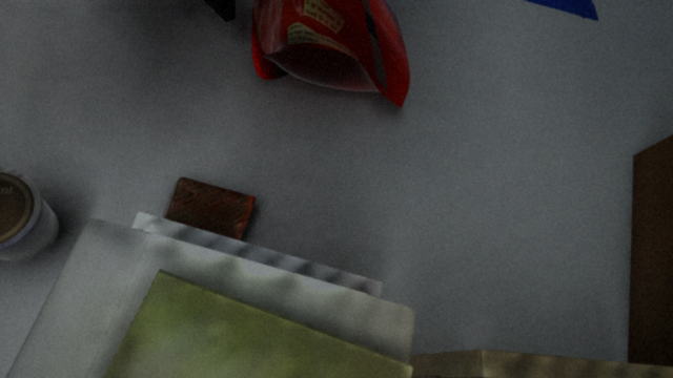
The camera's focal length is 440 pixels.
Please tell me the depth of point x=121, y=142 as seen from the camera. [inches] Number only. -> 11.4
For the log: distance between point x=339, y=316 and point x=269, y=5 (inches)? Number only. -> 9.2
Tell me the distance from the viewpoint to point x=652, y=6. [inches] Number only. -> 19.8
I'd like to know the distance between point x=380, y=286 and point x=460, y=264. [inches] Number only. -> 7.2
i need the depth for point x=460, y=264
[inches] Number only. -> 12.6
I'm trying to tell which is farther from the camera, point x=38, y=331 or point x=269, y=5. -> point x=269, y=5
